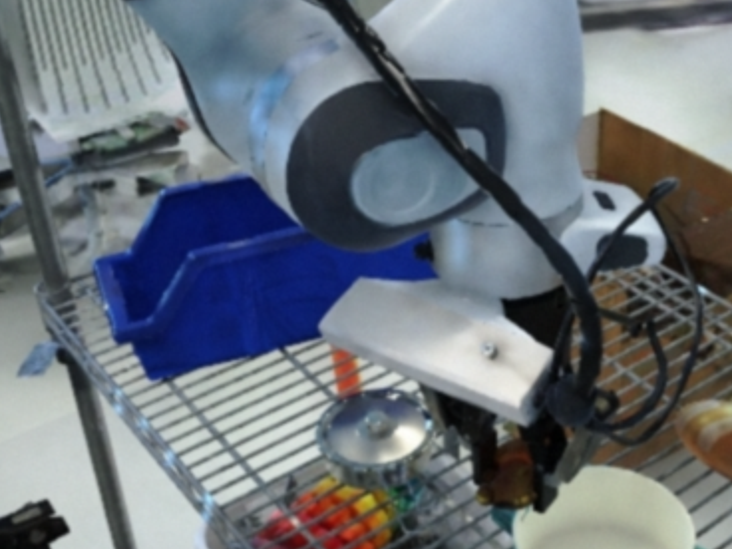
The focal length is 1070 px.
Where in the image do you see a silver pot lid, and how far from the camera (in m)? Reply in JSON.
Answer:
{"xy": [343, 438], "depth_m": 0.871}

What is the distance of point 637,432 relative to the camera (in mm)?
1796

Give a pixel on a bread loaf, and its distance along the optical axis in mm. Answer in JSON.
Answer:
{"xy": [731, 428], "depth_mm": 797}

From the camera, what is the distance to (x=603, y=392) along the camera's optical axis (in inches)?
24.81

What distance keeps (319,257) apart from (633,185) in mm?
1147

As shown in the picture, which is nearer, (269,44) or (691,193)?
(269,44)

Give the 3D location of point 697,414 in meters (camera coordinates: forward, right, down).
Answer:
(0.822, 0.261, 0.111)

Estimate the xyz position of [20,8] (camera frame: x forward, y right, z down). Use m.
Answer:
(2.122, -0.644, -0.501)

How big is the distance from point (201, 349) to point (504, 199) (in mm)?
592

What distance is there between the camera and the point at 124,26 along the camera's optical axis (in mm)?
2223

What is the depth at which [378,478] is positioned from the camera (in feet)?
2.77

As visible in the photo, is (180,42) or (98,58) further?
(98,58)

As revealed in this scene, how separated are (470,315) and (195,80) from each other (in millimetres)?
189

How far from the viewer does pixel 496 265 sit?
0.57 m

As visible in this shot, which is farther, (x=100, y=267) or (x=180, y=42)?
(x=100, y=267)

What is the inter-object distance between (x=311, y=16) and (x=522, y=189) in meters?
0.14

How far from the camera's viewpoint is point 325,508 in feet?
4.37

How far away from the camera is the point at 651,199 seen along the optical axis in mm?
511

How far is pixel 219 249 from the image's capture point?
0.94m
